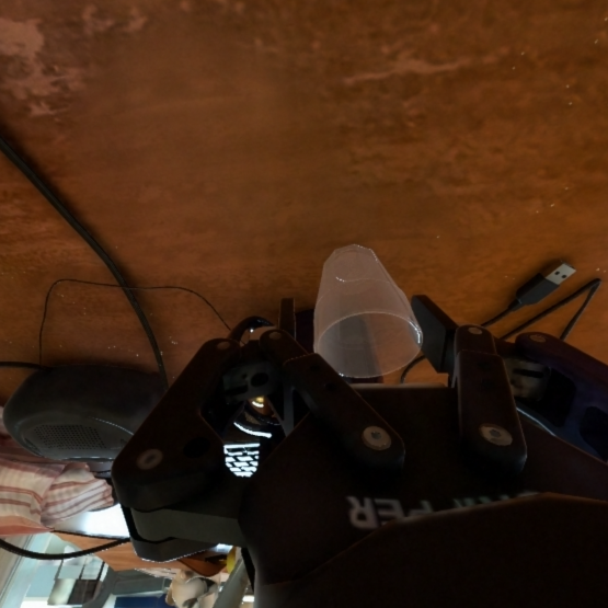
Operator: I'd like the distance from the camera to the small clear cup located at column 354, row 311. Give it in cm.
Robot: Maybe 14.0 cm.
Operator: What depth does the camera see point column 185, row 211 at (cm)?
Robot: Around 17.3 cm.
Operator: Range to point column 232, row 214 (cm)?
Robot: About 17.5 cm.
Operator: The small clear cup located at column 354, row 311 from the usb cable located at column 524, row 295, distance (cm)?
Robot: About 13.9 cm, straight-line.
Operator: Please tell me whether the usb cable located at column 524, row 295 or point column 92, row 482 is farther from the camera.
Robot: Point column 92, row 482 is deeper.
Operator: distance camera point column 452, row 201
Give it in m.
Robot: Its depth is about 0.174 m.
